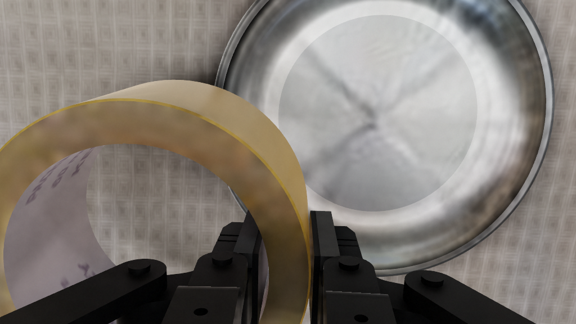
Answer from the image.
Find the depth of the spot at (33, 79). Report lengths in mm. Maybe 209 millimeters.
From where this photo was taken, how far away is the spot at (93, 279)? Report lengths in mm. It's roughly 105 millimeters from the lens.
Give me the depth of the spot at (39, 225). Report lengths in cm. The depth is 15 centimeters.
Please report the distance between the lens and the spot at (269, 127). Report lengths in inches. About 6 inches.
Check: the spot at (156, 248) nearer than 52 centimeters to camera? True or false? True.
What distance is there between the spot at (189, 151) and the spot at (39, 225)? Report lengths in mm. Estimated: 63 millimeters.
